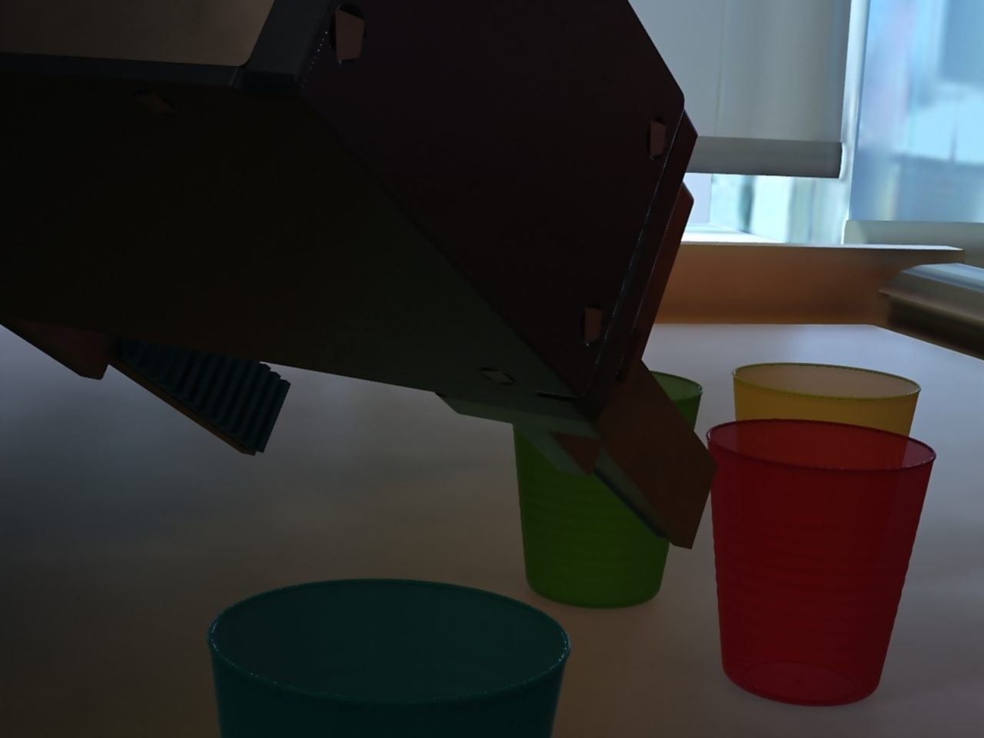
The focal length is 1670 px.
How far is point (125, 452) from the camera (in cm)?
84.2
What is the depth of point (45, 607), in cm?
60.3
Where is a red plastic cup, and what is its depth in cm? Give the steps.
Pixel: (826, 489)
Edge pixels: (714, 553), (906, 572)
Span in the image = sqrt((906 - 714)^2 + (572 - 553)^2) = 193 px
Physical span: about 6.2 cm
Distance from the camera = focal length * physical span / span in the image = 1670 * 6.2 / 193 = 53.6 cm
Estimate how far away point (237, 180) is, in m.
0.168
